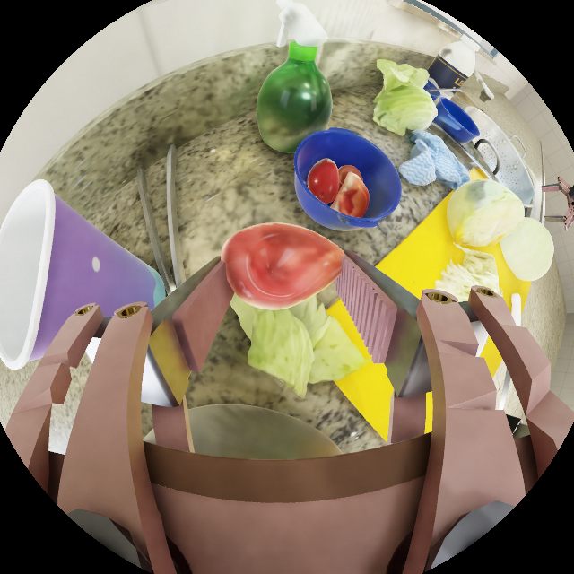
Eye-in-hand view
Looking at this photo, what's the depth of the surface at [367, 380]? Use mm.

Around 206 mm

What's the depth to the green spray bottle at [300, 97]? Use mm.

Around 151 mm

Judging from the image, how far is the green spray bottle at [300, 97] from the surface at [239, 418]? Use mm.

Around 287 mm

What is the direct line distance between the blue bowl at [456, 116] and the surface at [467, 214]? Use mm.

Around 342 mm

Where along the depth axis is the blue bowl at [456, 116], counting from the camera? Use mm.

Around 273 mm

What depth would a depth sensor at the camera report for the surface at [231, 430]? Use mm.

Around 126 mm

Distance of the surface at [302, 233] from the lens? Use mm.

Around 92 mm

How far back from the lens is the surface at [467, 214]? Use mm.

Around 193 mm

